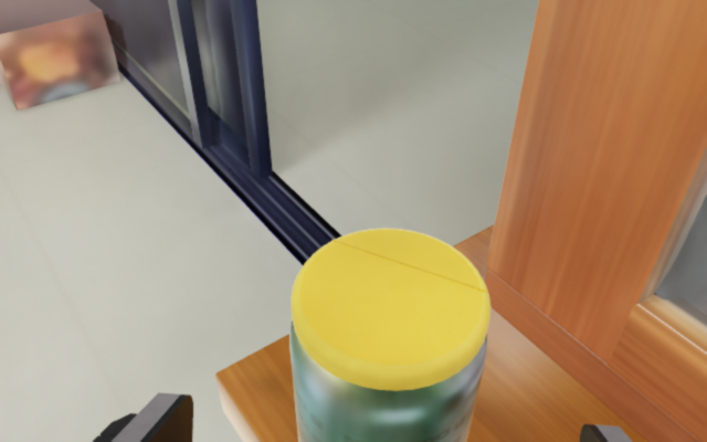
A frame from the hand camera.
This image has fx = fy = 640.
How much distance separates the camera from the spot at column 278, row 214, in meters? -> 1.696m
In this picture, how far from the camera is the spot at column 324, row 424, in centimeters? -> 21.1cm
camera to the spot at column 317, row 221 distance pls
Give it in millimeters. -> 1677mm
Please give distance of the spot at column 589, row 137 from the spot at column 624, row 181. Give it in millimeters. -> 22mm
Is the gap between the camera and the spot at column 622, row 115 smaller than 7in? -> no
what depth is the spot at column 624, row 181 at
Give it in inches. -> 9.8in
